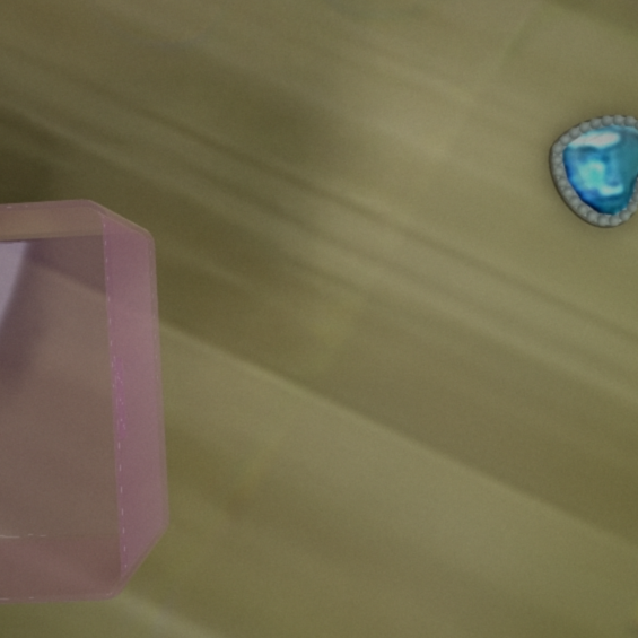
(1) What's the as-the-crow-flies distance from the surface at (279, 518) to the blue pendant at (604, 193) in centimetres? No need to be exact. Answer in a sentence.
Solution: A straight line from the surface at (279, 518) to the blue pendant at (604, 193) would be 14 centimeters long.
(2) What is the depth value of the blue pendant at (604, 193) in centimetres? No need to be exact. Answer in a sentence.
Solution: Relative to the camera, the blue pendant at (604, 193) sits at a depth of 23 centimeters.
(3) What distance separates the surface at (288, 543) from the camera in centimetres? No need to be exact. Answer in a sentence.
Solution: The camera sees the surface at (288, 543) at a depth of 24 centimeters.
